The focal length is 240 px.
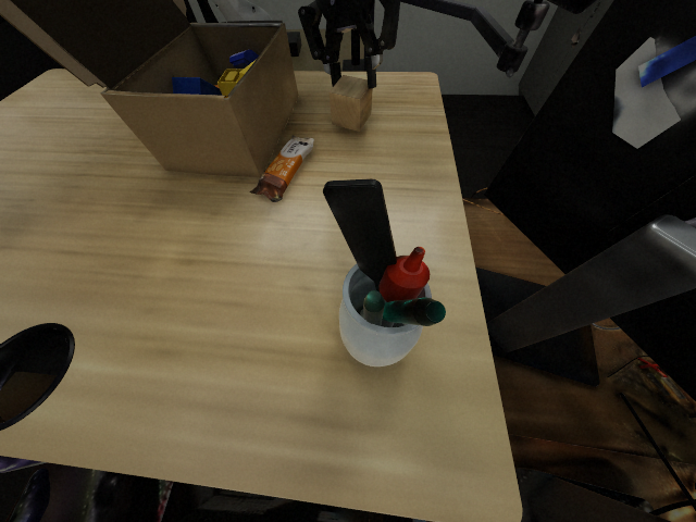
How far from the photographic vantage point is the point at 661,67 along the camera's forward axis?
0.811 ft

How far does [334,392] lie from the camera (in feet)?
0.699

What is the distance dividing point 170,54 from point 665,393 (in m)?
1.042

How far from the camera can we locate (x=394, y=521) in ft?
2.947

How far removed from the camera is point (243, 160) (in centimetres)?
33.3

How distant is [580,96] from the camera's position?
32.1 cm

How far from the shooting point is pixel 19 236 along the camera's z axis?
0.313 meters

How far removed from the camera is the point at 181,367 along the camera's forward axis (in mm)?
227

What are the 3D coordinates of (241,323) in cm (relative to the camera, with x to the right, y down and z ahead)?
(-10.9, 6.4, 24.7)

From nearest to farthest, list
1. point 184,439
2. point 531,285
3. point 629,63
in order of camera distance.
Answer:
point 184,439 → point 629,63 → point 531,285

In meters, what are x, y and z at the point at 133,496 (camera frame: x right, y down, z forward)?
(-0.552, 0.605, 0.616)

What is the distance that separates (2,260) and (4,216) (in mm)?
86

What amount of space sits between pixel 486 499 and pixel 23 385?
1956mm

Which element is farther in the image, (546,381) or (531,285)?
(531,285)

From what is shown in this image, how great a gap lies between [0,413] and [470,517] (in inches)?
77.28

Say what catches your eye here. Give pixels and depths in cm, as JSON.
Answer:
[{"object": "red glue bottle", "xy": [399, 283], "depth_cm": 13.6}, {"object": "green marker", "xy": [419, 314], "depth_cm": 10.5}]

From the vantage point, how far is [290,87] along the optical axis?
0.426 meters

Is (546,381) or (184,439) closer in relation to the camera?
(184,439)
